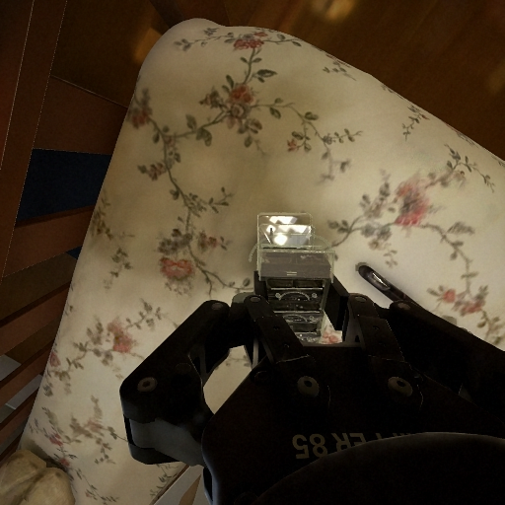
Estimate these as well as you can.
**Question:** How far are the pincers' tips from the black razor at (x=381, y=280)?
**Answer:** 4.3 inches.

